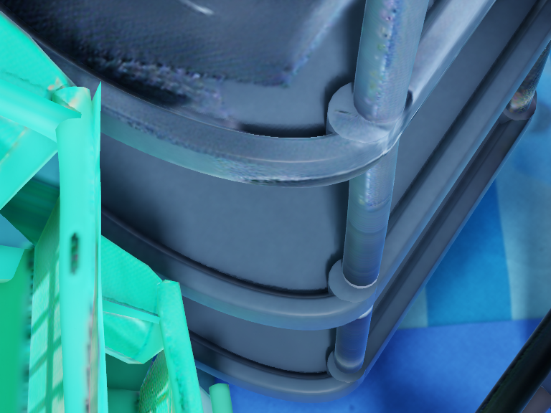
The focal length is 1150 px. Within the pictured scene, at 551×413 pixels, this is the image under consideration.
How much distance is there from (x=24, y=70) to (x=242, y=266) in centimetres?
39.7

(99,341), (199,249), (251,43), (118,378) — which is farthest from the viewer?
(199,249)

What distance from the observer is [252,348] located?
1002 mm

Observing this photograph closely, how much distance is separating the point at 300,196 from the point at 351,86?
27.1 cm

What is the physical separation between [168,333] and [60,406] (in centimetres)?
22.0

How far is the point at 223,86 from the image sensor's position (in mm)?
579

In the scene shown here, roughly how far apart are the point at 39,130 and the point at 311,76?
191mm

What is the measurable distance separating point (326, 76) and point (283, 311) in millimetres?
231

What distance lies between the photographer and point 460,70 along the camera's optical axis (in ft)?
2.821

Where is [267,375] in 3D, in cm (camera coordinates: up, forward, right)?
(-14.3, 97.3, -0.7)

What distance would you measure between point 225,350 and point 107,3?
18.31 inches

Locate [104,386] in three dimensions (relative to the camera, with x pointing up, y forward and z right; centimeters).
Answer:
(-6.1, 39.3, -5.8)

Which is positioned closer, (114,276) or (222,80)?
(222,80)

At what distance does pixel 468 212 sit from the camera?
1030mm

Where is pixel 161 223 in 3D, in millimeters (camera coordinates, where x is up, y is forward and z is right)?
(-12, 815, -80)

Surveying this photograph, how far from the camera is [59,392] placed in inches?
16.56

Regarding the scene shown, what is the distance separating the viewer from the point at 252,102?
0.576m

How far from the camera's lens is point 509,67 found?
83.8cm

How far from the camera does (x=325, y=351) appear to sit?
100.1 cm

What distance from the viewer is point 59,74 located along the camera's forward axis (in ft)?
1.425

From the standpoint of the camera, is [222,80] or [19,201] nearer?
[19,201]

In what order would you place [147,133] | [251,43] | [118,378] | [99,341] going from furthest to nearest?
[118,378], [251,43], [147,133], [99,341]

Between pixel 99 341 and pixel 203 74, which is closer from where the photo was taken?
pixel 99 341
